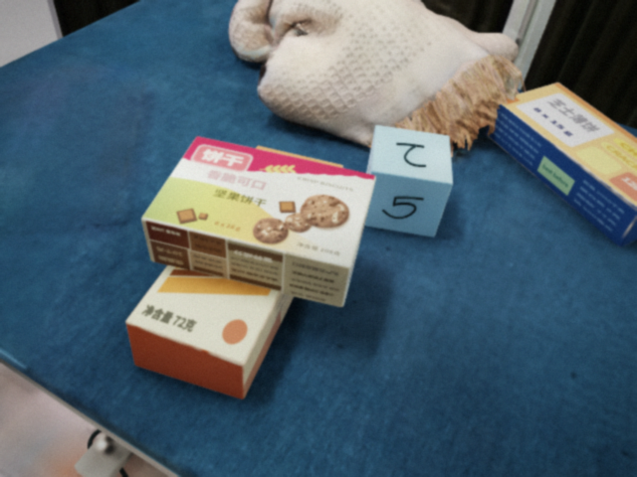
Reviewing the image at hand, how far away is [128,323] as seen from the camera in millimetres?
378

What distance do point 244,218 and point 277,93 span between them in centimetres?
24.6

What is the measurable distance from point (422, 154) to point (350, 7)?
0.667 feet

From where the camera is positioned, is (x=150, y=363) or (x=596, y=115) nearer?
(x=150, y=363)

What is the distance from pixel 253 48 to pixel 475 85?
0.907ft

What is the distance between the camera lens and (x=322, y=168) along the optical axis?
0.434 meters

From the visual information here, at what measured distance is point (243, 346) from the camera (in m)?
0.371

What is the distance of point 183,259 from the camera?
40.5 centimetres

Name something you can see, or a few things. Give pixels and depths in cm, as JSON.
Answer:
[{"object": "egg roll box", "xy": [183, 312], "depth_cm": 38.6}, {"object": "light blue number cube", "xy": [422, 190], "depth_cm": 48.6}, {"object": "cookie box", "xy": [295, 242], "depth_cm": 37.8}]

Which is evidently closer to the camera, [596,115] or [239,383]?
[239,383]

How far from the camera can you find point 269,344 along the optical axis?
0.426m

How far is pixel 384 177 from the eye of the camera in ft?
1.581

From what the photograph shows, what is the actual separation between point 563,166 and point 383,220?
20.0 cm

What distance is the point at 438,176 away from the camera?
1.578 feet

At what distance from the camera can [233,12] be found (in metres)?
0.702

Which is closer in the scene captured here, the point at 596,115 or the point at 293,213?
the point at 293,213

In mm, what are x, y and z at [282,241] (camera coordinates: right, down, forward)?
(-25, 2, 378)

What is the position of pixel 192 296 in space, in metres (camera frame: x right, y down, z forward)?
(-0.090, 0.042, 0.396)
